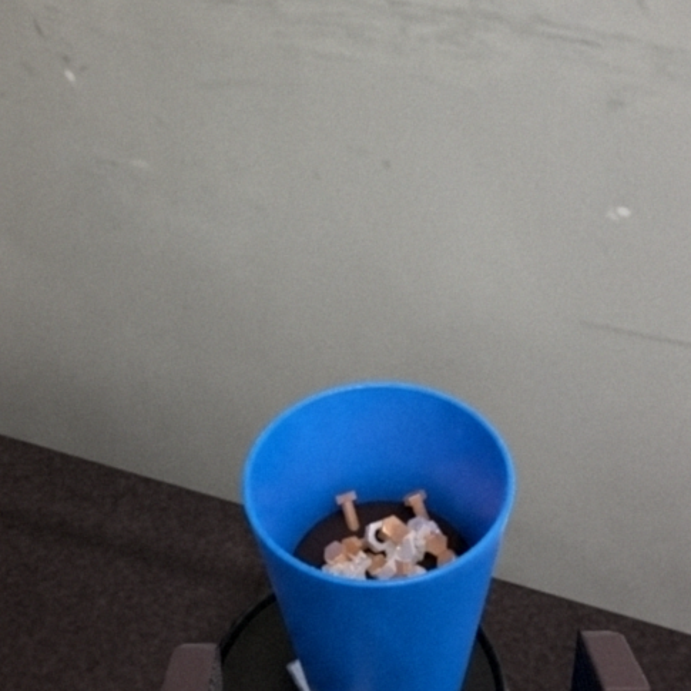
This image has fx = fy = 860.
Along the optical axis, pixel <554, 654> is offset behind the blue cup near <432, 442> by 133 mm.
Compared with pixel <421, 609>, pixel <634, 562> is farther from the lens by 543 mm.
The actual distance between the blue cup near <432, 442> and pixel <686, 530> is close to 536 mm.
